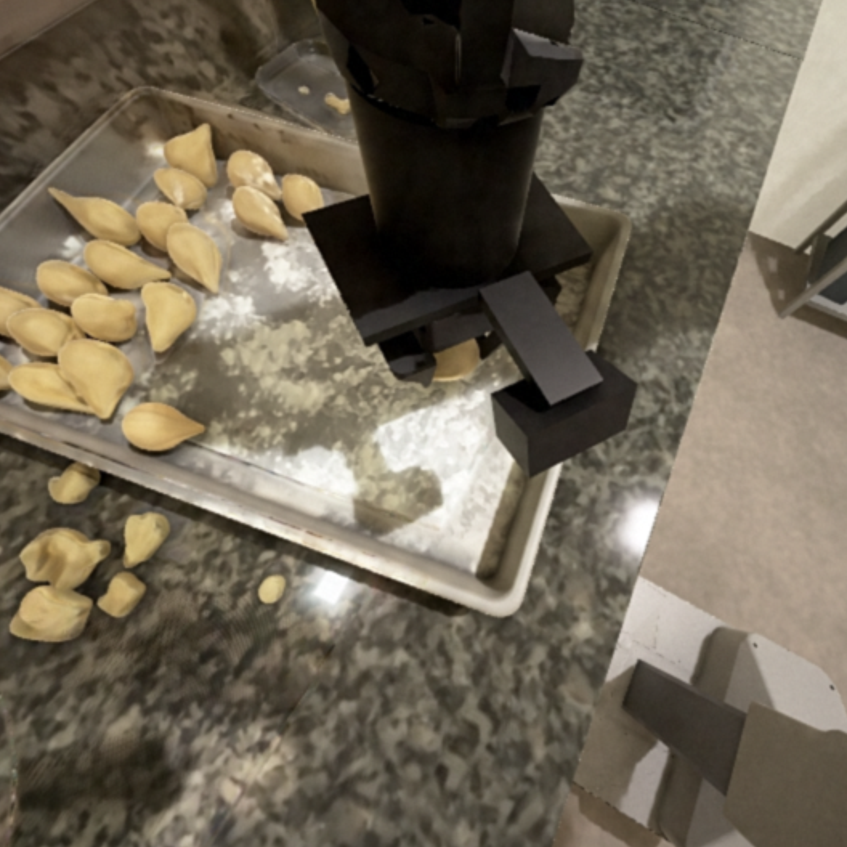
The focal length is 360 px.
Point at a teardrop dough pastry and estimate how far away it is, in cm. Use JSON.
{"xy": [148, 422], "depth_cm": 21.4}
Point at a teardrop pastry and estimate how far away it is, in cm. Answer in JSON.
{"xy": [132, 275], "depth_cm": 26.1}
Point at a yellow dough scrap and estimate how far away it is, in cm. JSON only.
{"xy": [74, 488], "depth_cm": 21.8}
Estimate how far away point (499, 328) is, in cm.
12.0
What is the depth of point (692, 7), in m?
0.437
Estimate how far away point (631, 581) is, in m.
0.231
